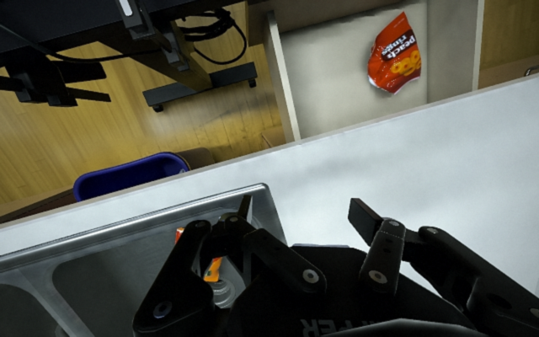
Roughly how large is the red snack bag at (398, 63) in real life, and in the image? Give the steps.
Actual size ~ 12.9 cm
Endpoints: (378, 34), (410, 81)
Size in pixels = sqrt((410 - 378)**2 + (81 - 34)**2) = 57 px
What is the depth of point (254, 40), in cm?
37.2
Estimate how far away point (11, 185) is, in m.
1.040
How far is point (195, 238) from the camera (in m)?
0.090
